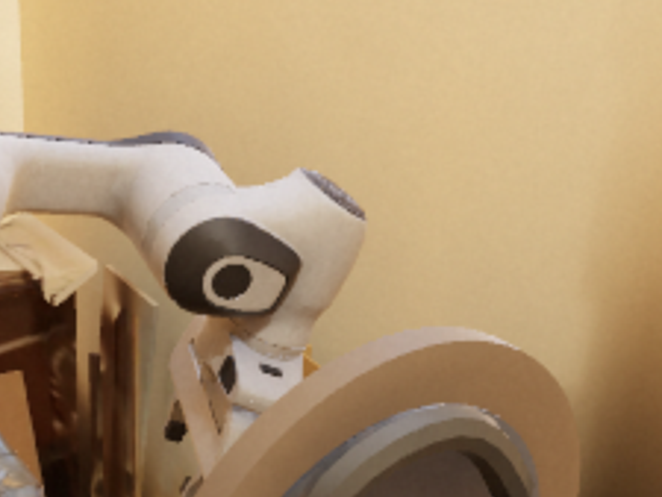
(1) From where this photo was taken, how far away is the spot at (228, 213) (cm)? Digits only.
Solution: 84.5
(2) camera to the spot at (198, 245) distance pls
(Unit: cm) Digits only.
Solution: 83.3
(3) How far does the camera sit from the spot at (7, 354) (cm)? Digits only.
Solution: 212.7
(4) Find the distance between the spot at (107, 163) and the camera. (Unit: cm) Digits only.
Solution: 89.7
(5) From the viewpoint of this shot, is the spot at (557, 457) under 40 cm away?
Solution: no
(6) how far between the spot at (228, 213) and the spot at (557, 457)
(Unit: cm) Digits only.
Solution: 29.7
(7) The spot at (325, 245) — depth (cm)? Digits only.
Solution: 89.3
